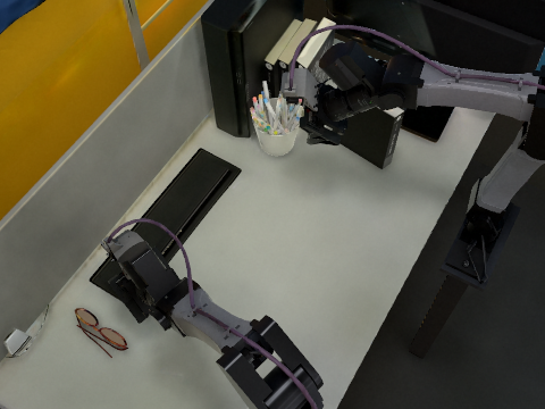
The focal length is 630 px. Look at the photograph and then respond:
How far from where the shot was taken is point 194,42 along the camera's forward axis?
130.8 cm

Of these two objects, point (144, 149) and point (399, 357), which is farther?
point (399, 357)

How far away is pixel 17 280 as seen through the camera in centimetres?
113.4

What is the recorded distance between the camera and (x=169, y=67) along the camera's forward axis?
1265 millimetres

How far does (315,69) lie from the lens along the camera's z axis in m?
1.42

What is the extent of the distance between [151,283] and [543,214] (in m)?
1.68

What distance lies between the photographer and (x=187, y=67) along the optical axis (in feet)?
4.36

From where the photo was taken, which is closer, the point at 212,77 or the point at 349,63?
the point at 349,63

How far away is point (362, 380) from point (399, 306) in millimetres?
278

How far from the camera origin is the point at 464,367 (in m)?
1.94

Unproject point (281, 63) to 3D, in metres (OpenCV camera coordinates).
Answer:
(0.019, -0.309, 1.369)

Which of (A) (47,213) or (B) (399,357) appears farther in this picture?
(B) (399,357)

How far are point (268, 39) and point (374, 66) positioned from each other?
0.36m

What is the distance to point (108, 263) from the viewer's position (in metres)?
1.33

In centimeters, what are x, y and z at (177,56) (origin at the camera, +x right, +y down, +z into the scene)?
(-19.2, -30.1, 127.2)

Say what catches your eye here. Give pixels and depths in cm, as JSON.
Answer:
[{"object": "red glasses", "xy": [122, 341], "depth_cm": 122.5}, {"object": "black rectangular tray", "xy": [218, 193], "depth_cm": 141.2}, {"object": "white clamp", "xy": [15, 345], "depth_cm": 120.5}]

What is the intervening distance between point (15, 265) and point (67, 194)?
15.3cm

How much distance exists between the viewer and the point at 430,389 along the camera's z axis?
1910 millimetres
